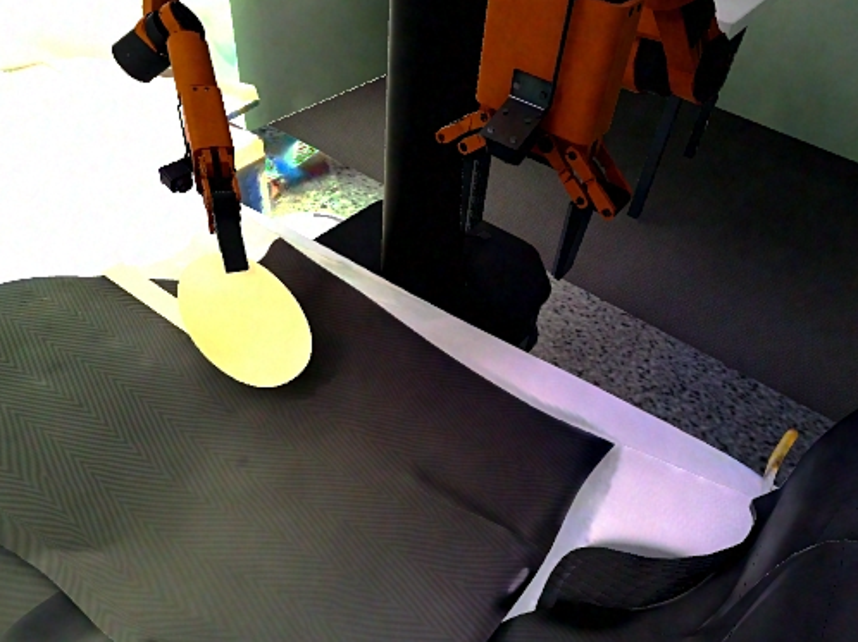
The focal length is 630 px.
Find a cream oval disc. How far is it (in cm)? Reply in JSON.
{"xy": [261, 329], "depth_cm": 61.7}
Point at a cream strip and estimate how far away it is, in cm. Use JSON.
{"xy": [119, 276], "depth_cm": 69.7}
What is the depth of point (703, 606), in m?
0.479
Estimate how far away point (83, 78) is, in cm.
156.2
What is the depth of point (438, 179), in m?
1.047
